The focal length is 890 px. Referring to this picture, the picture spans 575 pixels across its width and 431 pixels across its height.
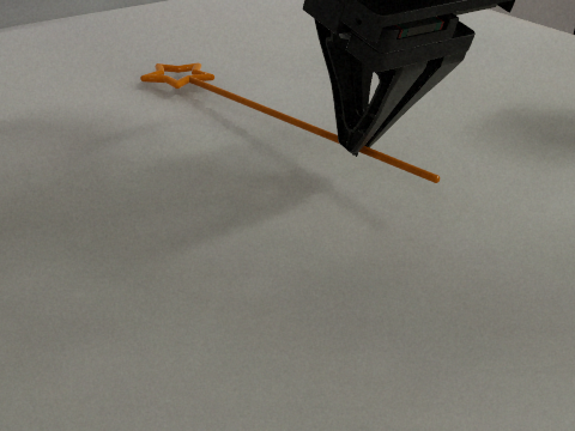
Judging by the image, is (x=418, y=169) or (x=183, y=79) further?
(x=183, y=79)

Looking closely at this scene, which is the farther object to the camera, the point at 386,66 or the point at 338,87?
the point at 338,87

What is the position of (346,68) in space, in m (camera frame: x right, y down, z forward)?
(0.030, -0.075, 0.453)

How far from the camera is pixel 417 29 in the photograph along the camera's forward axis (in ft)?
1.278

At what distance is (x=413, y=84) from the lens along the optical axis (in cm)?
43.7

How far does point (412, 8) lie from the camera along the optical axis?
0.382 metres

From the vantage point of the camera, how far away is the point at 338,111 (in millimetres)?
466

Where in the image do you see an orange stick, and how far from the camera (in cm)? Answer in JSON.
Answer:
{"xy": [194, 68], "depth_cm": 58.8}

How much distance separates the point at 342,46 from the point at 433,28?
63 millimetres

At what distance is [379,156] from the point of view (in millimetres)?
460

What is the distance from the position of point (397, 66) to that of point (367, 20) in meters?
0.030

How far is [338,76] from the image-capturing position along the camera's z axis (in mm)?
451

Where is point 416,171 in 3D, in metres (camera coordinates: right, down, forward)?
(0.064, -0.022, 0.443)

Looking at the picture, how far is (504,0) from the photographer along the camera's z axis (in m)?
0.424

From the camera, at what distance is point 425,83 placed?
17.06 inches

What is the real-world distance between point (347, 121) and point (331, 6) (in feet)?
0.286

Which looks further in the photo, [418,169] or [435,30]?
[418,169]

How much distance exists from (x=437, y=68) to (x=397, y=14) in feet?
0.189
